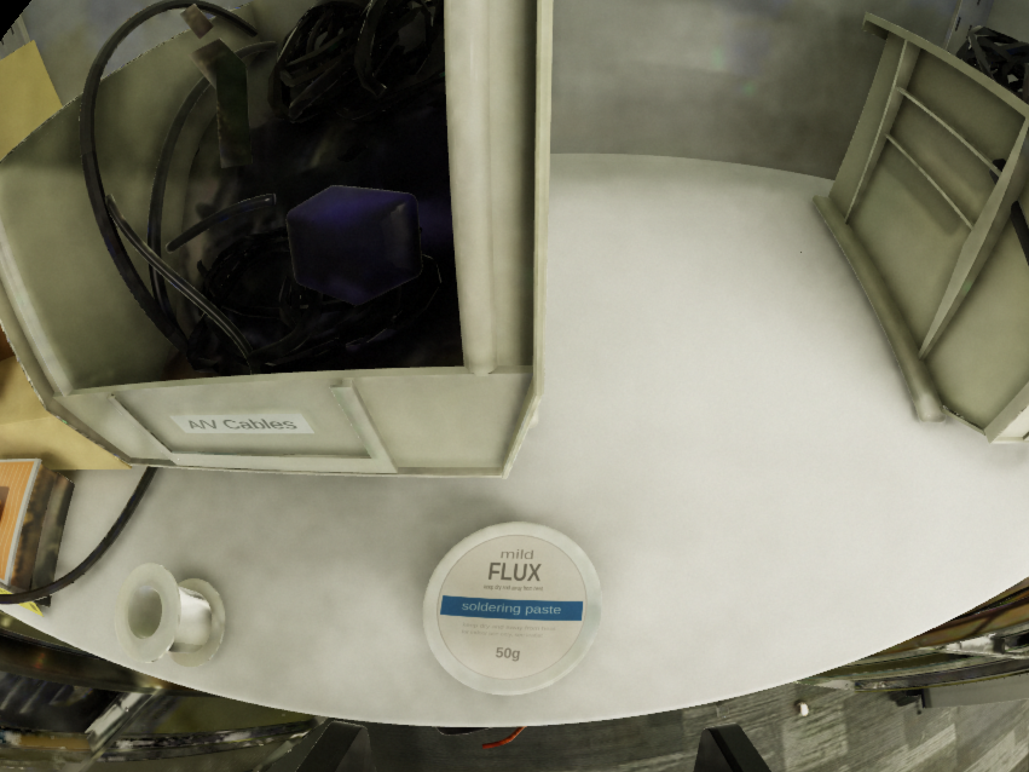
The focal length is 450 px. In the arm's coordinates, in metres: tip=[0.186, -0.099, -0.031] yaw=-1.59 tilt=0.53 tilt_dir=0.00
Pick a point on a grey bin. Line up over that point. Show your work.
Grey bin: at (379, 420)
Going straight down, the gripper lands at: (536, 712)
Gap right in the picture ≈ -0.046 m
Gap up in the picture ≈ 0.084 m
Picture right, in the arm's axes = (cos(yaw), sin(yaw)) = (cos(-1.59), sin(-1.59)) = (-0.019, -1.000)
Picture up, in the arm's axes = (-sin(yaw), cos(yaw)) = (1.000, -0.019)
Move = gap right × picture right + gap up × picture up = -0.046 × (-0.019, -1.000) + 0.084 × (1.000, -0.019) = (0.085, 0.044) m
New position = tip + move = (0.186, -0.099) + (0.085, 0.044) = (0.271, -0.055) m
Distance to move = √(0.085² + 0.044²) = 0.096 m
Lined up before the move (within 0.02 m)? 0.096 ≥ 0.02, so no
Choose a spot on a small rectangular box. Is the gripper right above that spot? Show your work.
Small rectangular box: at (36, 485)
Going straight down, the gripper lands at: (536, 712)
Gap right in the picture ≈ -0.298 m
Gap up in the picture ≈ 0.060 m
Picture right, in the arm's axes = (cos(yaw), sin(yaw)) = (cos(-1.59), sin(-1.59)) = (-0.019, -1.000)
Picture up, in the arm's axes = (-sin(yaw), cos(yaw)) = (1.000, -0.019)
Move = gap right × picture right + gap up × picture up = -0.298 × (-0.019, -1.000) + 0.060 × (1.000, -0.019) = (0.066, 0.297) m
New position = tip + move = (0.186, -0.099) + (0.066, 0.297) = (0.252, 0.198) m
Distance to move = √(0.066² + 0.297²) = 0.304 m
Lined up (within 0.02 m)? 0.304 ≥ 0.02, so no
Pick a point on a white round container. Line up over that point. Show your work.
White round container: at (509, 605)
Going straight down, the gripper lands at: (536, 712)
Gap right in the picture ≈ -0.008 m
Gap up in the picture ≈ 0.038 m
Picture right, in the arm's axes = (cos(yaw), sin(yaw)) = (cos(-1.59), sin(-1.59)) = (-0.019, -1.000)
Picture up, in the arm's axes = (-sin(yaw), cos(yaw)) = (1.000, -0.019)
Move = gap right × picture right + gap up × picture up = -0.008 × (-0.019, -1.000) + 0.038 × (1.000, -0.019) = (0.038, 0.007) m
New position = tip + move = (0.186, -0.099) + (0.038, 0.007) = (0.224, -0.092) m
Distance to move = √(0.038² + 0.007²) = 0.039 m
Lined up before the move (within 0.02 m)? 0.039 ≥ 0.02, so no
